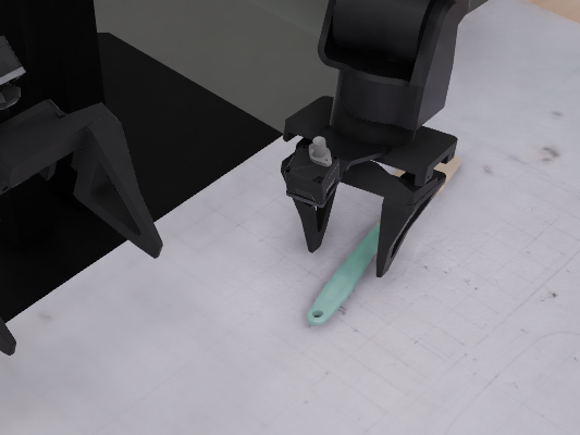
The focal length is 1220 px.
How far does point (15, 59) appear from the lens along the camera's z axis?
60.9cm

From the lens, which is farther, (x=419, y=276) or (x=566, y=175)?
(x=566, y=175)

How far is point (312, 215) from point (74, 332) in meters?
0.18

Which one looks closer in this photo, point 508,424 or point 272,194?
point 508,424

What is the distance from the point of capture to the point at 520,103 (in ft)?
3.33

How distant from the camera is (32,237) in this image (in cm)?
141.5

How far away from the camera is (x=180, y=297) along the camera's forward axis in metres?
0.84

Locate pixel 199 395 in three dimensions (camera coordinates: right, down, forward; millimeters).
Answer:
(-58, 113, 779)

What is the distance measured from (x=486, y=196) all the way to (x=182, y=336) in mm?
264

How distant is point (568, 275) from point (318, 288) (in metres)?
0.18

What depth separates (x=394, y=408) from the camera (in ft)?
2.53

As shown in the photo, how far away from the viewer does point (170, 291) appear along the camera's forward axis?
848 millimetres

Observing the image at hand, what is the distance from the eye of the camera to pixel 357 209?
91.5 cm

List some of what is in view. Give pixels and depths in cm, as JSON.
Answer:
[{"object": "green handled beige spatula", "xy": [352, 275], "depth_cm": 85.0}]

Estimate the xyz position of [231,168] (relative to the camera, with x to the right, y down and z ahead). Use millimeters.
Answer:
(-74, -62, 1532)

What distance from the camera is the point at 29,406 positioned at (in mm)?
771

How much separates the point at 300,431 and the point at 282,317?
3.86 inches

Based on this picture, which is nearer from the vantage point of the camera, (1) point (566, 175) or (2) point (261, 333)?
(2) point (261, 333)
